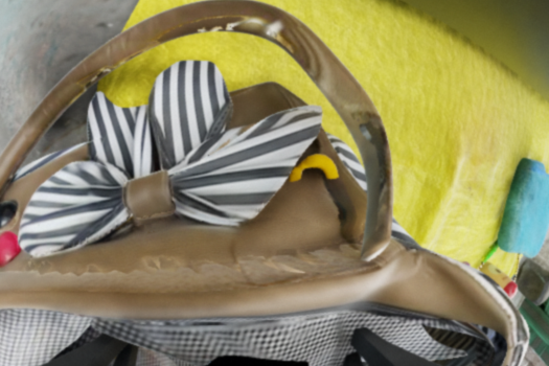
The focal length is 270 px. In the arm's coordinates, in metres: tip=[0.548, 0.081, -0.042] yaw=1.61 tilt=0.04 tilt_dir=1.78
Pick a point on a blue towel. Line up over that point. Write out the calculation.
Blue towel: pixel (523, 209)
Spot straight below the gripper: (236, 309)
Gap right in the image ≈ 0.399 m
Gap up in the image ≈ -0.004 m
Image right, in the arm's axes = (cos(yaw), sin(yaw)) = (cos(1.61), sin(1.61)) = (-0.039, 0.999)
Image up, in the arm's axes = (-sin(yaw), cos(yaw)) = (-0.999, -0.039)
Move = gap right · image right + gap up · image up = 0.399 · (-0.039, 0.999) + (-0.004) · (-0.999, -0.039) = (-0.012, 0.399) m
Target = tip + move = (0.548, 0.081) + (-0.012, 0.399) = (0.536, 0.480) m
Length of the move = √((-0.012)² + 0.399²) = 0.399 m
Lined up already (within 0.02 m)? 0.399 ≥ 0.02, so no
